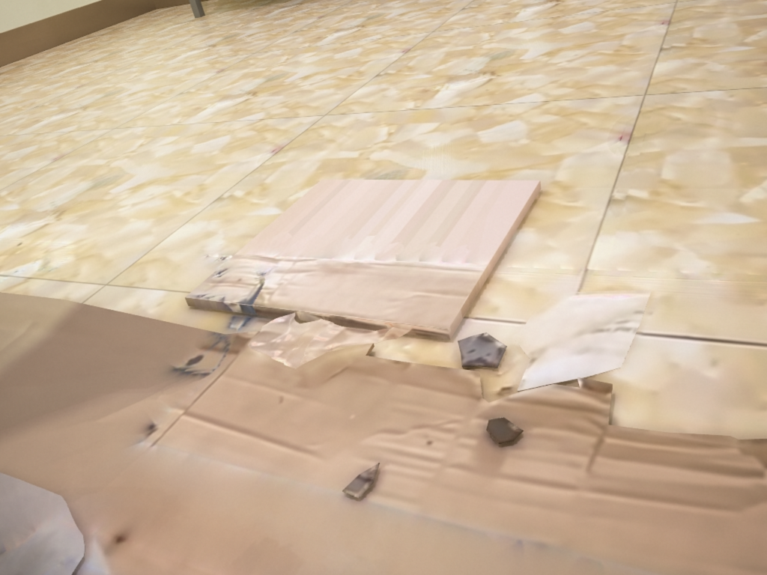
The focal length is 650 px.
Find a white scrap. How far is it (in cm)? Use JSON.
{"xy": [609, 327], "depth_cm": 47.4}
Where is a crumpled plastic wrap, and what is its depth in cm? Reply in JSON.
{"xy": [297, 343], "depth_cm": 52.8}
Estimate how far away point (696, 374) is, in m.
0.421
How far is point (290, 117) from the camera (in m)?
1.108
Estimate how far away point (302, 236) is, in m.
0.684
